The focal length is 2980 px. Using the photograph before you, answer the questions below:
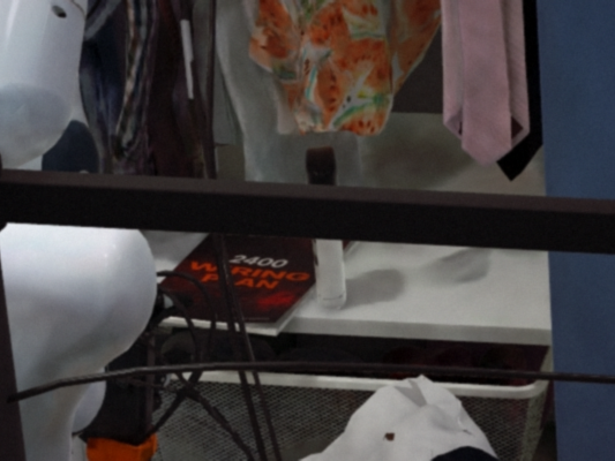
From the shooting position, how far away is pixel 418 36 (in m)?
3.022

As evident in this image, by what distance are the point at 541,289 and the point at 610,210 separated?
1241 mm

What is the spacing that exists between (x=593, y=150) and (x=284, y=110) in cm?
50.8

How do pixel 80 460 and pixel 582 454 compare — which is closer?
pixel 582 454

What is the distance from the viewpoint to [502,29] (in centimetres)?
252.0

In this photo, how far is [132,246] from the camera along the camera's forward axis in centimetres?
193.3

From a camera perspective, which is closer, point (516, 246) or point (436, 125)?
point (516, 246)

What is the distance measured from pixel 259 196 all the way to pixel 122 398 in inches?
38.49

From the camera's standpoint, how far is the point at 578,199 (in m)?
1.468

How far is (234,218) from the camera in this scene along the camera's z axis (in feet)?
4.828

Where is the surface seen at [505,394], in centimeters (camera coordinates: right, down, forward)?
(17.7, 14.7, 266.3)

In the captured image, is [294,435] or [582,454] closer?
[582,454]

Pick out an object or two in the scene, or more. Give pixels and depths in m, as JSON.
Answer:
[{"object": "pink tie", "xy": [480, 47], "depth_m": 2.524}, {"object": "mesh drawer", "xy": [539, 393], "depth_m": 2.668}]

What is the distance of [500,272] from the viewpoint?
273.4cm

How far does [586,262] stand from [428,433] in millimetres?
246

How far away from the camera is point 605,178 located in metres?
2.349

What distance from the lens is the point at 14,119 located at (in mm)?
1979

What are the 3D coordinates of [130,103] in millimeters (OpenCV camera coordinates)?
(-159, -115, 2690)
